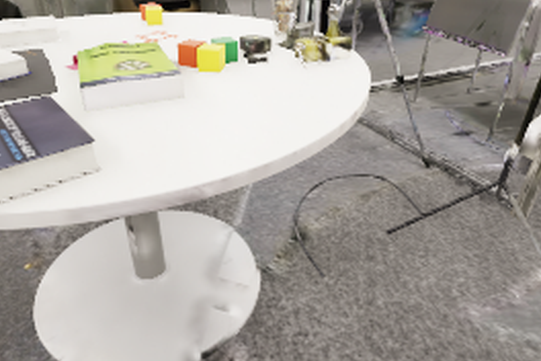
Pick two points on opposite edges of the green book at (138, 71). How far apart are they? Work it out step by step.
Real size ~ 17.6 cm
Opposite edges: (80, 79), (176, 66)
Apparent size = sqrt((176 - 80)**2 + (79 - 66)**2) = 97 px
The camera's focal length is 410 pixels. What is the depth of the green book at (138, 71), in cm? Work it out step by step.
Depth = focal length * real size / apparent size = 410 * 17.6 / 97 = 74.4 cm
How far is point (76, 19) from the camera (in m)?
1.409
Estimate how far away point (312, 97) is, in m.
0.775
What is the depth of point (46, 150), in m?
0.505
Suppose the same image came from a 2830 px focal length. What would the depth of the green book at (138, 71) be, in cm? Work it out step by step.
Depth = focal length * real size / apparent size = 2830 * 17.6 / 97 = 513.5 cm
